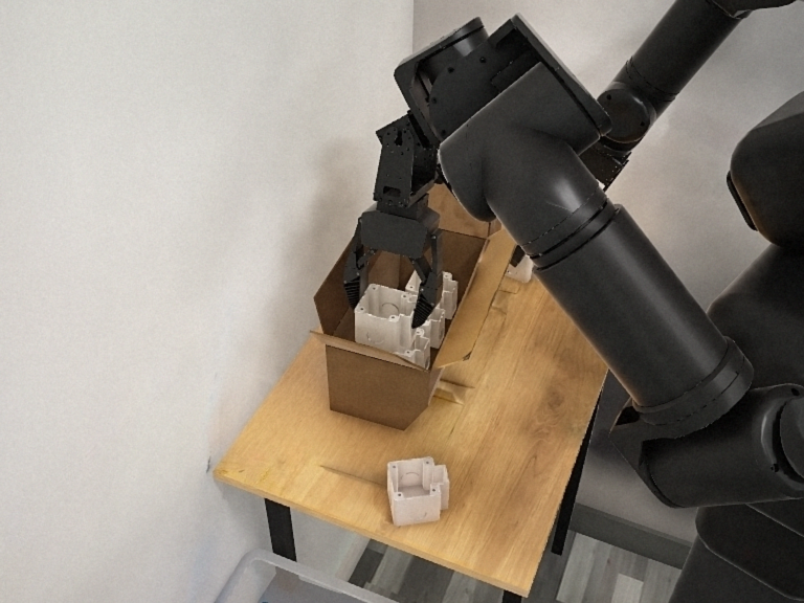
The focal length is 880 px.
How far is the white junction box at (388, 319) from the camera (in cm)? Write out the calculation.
Physical size: about 7.0 cm
Edges: (354, 310), (411, 325)
Size in pixels = sqrt((411 - 354)^2 + (325 - 310)^2) = 59 px
Depth = focal length * physical size / size in pixels = 880 * 7.0 / 59 = 104.4 cm
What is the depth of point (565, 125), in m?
0.665
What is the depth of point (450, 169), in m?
0.686
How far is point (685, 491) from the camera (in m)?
0.716
